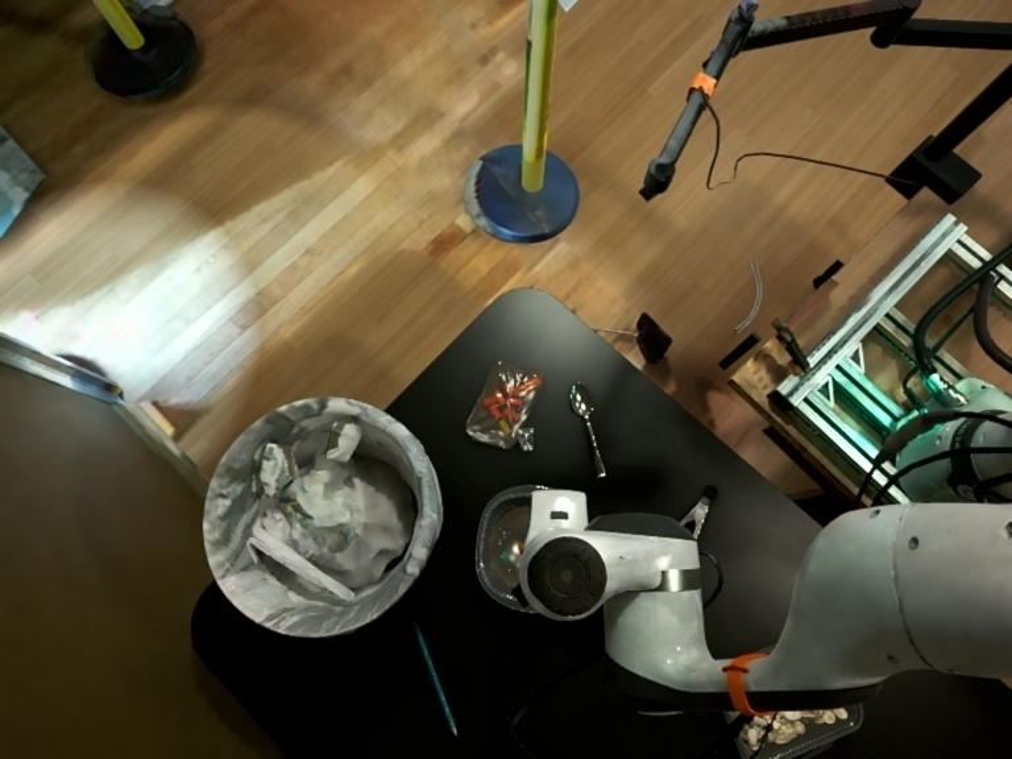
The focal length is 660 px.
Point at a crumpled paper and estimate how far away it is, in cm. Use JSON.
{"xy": [341, 502], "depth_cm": 87.9}
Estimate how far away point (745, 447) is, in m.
1.776
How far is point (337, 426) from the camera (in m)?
0.812
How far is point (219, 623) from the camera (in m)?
1.008
